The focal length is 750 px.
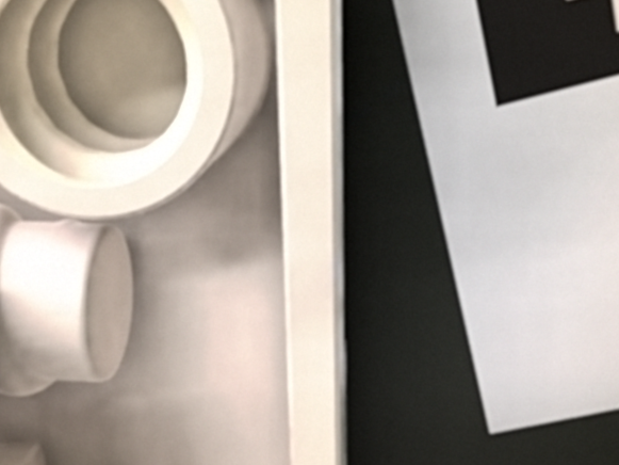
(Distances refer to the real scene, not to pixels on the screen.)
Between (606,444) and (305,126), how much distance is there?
0.260 feet

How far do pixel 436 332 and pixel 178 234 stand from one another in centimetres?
4.3

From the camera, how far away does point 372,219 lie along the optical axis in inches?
4.44

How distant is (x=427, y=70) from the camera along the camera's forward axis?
0.106 metres

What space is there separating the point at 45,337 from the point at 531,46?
7.4cm

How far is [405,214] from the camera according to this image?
11.2cm

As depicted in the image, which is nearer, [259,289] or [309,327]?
[309,327]

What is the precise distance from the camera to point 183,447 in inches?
4.63

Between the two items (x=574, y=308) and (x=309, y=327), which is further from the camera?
(x=574, y=308)

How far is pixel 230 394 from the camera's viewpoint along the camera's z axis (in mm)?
114

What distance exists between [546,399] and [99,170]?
7.8cm

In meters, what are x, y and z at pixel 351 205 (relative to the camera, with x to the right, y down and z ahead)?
(0.006, -0.004, 0.112)

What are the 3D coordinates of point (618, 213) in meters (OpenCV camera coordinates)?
(0.045, -0.003, 0.110)

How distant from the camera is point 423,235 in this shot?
4.45 inches

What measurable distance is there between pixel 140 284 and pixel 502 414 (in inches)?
2.39

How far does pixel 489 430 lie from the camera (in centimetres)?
12.1

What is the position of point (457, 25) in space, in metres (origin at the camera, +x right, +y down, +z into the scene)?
(0.020, -0.028, 0.104)

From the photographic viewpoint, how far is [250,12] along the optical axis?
0.302ft

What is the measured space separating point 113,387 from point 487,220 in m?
0.062

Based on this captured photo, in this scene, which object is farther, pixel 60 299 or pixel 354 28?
pixel 354 28

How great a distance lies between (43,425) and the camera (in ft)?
0.386
